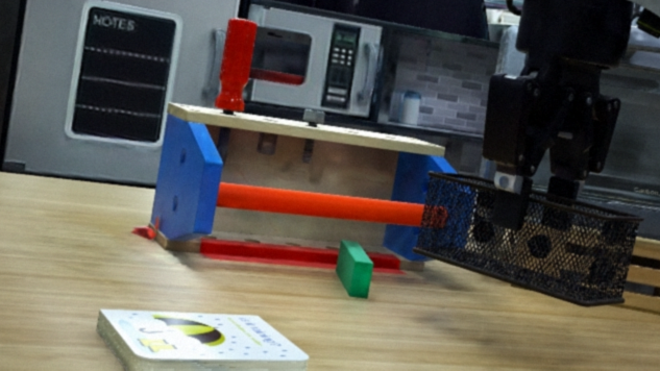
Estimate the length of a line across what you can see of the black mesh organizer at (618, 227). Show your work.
Physical size ~ 15.7 cm
Opposite edges: (422, 214), (629, 265)
Apparent size = sqrt((629 - 422)**2 + (265 - 214)**2) = 213 px
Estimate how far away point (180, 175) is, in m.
0.849
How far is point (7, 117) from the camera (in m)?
1.308
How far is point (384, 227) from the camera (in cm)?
100.7
